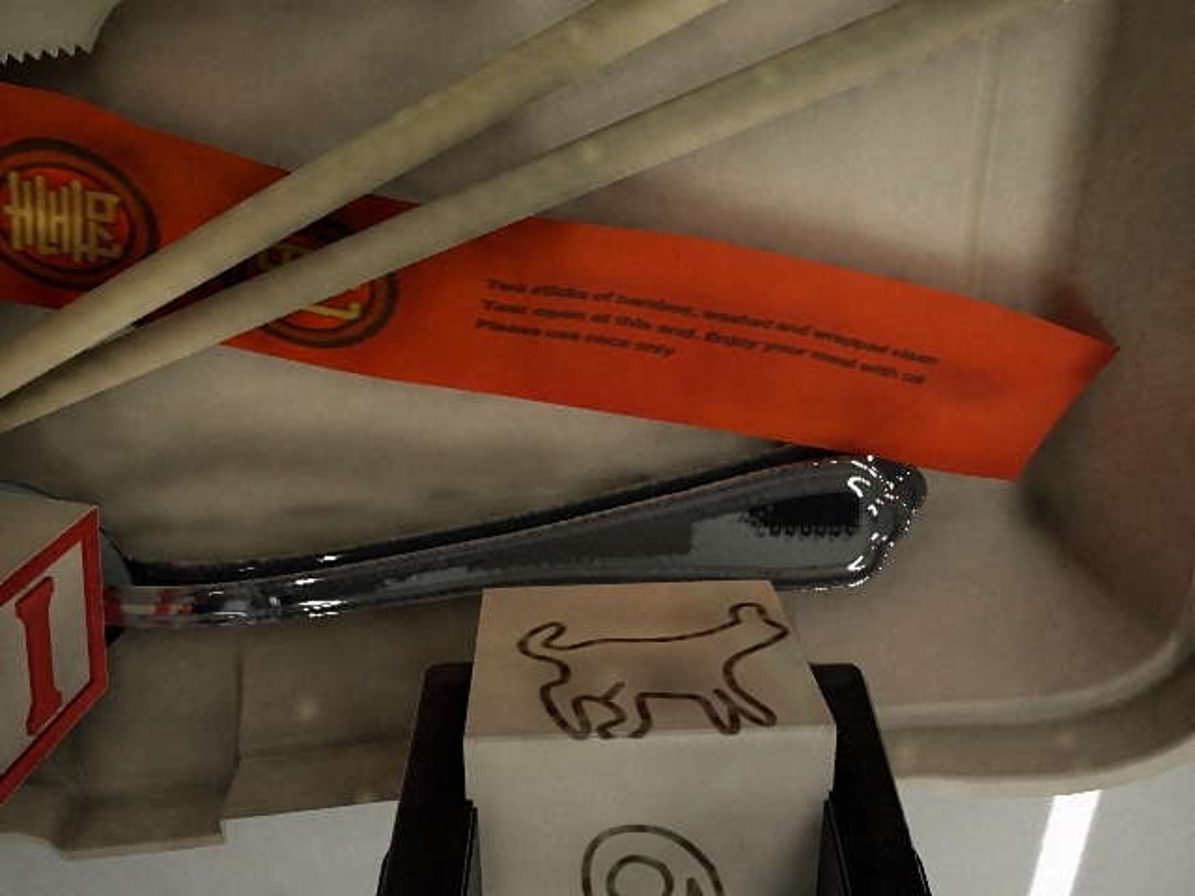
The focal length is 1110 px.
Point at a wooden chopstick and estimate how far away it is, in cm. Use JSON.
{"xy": [699, 114], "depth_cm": 10.0}
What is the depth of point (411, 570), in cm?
15.0
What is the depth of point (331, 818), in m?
0.21
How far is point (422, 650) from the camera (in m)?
0.16
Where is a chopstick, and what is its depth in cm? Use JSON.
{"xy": [518, 66], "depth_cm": 9.9}
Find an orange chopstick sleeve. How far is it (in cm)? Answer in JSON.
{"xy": [1007, 391], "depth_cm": 14.3}
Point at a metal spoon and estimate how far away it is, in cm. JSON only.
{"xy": [831, 519], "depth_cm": 15.1}
